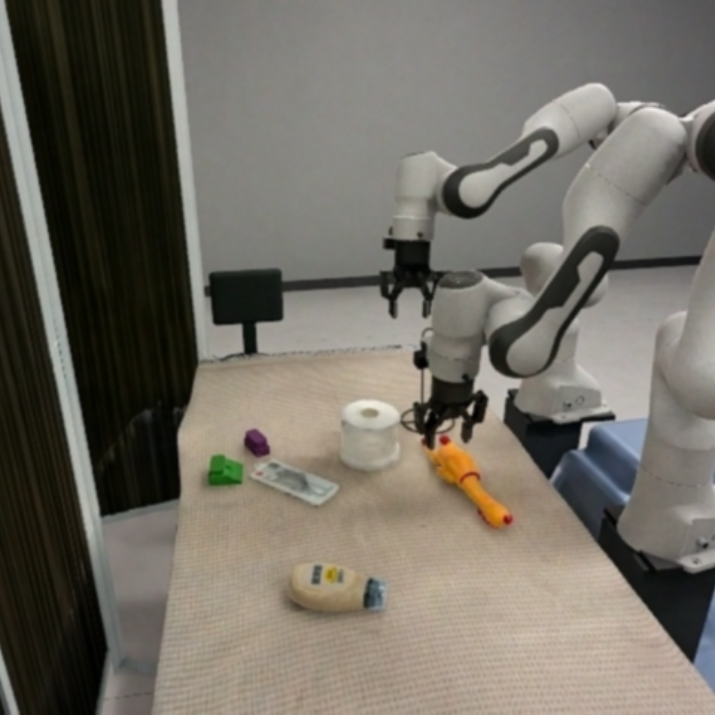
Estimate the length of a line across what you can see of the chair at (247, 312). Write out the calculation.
True size ~ 25.8 cm
Edges: (211, 315), (282, 311)
Size in pixels = sqrt((282 - 211)**2 + (315 - 311)**2) = 71 px
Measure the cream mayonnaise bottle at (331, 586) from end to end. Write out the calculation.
True size ~ 14.8 cm
Edges: (289, 586), (387, 586)
Size in pixels = 387 - 289 = 98 px
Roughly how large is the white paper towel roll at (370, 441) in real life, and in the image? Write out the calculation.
True size ~ 15.8 cm
Edges: (370, 399), (370, 470)
Size in pixels = 470 - 399 = 71 px
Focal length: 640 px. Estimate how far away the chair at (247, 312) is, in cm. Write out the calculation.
Distance from the camera = focal length * true size / size in pixels = 640 * 25.8 / 71 = 232.6 cm
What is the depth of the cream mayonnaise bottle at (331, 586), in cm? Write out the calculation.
Distance from the camera = focal length * true size / size in pixels = 640 * 14.8 / 98 = 96.7 cm
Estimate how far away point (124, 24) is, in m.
1.703
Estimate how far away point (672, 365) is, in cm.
94.3
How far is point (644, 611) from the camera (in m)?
0.968
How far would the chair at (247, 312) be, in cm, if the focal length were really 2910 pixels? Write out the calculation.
Distance from the camera = focal length * true size / size in pixels = 2910 * 25.8 / 71 = 1057.4 cm
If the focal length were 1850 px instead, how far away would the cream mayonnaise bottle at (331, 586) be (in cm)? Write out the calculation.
Distance from the camera = focal length * true size / size in pixels = 1850 * 14.8 / 98 = 279.4 cm
